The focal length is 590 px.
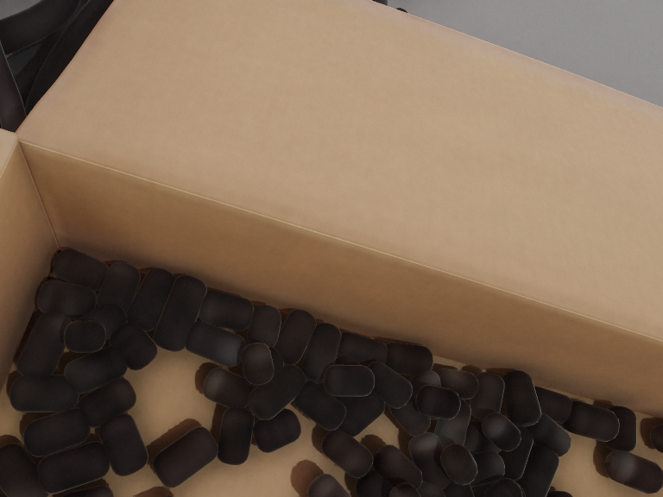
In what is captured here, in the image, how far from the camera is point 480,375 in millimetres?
294

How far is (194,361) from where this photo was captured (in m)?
0.27

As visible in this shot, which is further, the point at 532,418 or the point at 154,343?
the point at 532,418

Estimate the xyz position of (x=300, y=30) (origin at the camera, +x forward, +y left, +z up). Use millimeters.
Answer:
(270, 14, 99)

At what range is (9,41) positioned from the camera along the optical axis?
0.28m

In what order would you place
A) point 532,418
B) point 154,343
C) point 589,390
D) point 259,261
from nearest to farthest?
point 259,261, point 154,343, point 532,418, point 589,390

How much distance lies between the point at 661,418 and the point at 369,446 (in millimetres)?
166

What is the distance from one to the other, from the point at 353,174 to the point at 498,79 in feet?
0.40

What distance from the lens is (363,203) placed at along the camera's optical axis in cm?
21.4

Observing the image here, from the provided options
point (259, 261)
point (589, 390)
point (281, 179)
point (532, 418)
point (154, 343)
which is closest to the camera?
point (281, 179)

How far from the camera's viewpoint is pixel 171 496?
243mm

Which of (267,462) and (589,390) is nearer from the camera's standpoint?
(267,462)

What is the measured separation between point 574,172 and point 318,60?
12.3 centimetres

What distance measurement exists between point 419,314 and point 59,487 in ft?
0.53

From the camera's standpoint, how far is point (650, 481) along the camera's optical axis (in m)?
0.30

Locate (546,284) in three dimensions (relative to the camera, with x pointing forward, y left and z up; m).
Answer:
(0.223, -0.079, -0.013)

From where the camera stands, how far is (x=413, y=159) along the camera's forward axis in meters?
0.24

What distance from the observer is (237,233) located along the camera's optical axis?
215 mm

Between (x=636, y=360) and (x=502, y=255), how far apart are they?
8.3 cm

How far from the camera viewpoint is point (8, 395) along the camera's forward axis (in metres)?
0.24

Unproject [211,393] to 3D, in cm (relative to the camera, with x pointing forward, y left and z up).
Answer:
(25.6, 5.2, -6.3)

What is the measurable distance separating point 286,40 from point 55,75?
0.411ft
